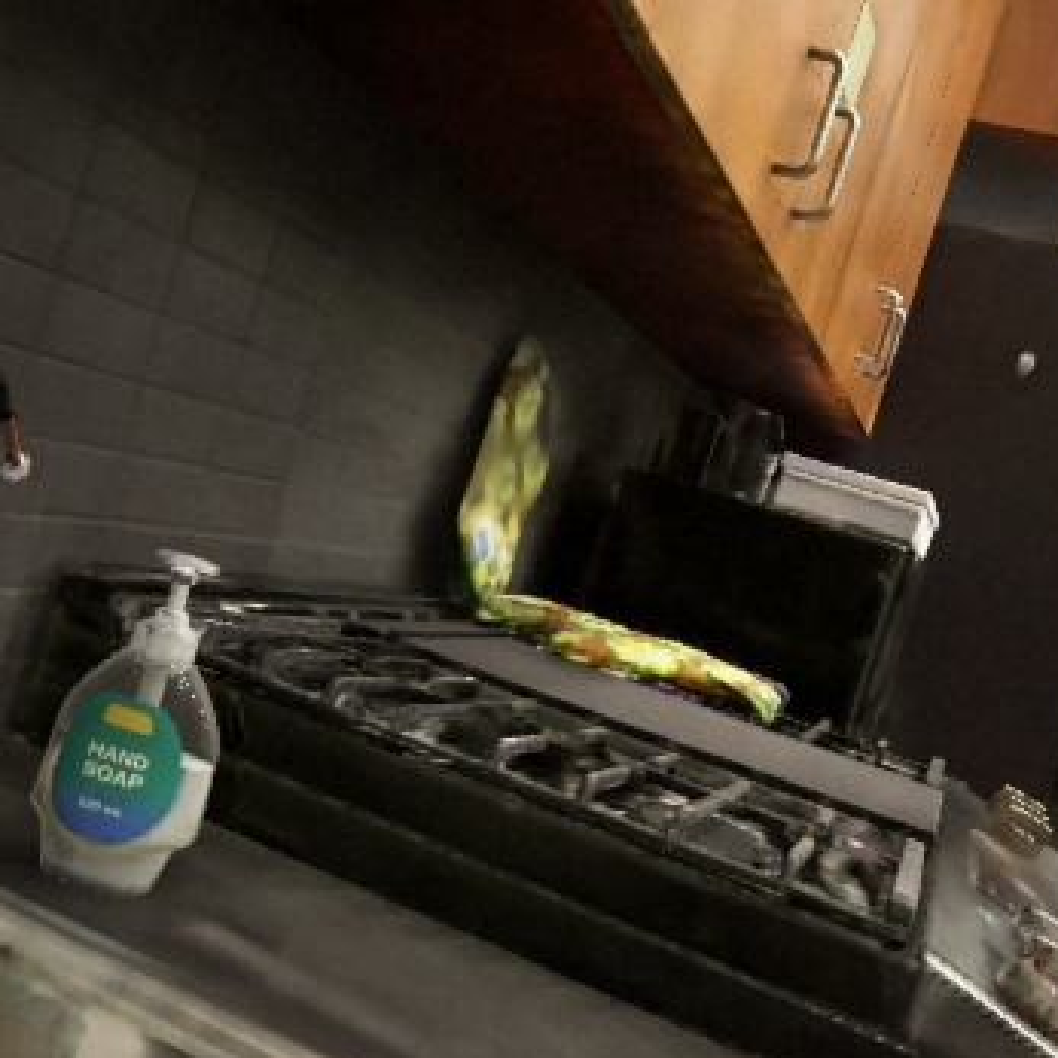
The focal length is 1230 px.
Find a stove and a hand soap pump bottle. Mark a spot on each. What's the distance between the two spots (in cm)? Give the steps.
Stove: at (913, 855), depth ≈ 79.7 cm
Hand soap pump bottle: at (141, 760), depth ≈ 59.6 cm
Offset in the image plane ≈ 43.5 cm
Depth offset = 79.7 − 59.6 = 20.1 cm
Straight-line distance = √(offset in the image plane² + depth offset²) = √(43.5² + 20.1²) = 47.9 cm
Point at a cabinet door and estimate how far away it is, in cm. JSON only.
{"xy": [858, 272], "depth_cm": 150.6}
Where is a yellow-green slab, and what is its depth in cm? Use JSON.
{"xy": [529, 388], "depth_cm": 133.4}
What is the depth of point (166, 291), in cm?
81.2
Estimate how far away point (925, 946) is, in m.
0.644
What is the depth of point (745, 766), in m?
0.910
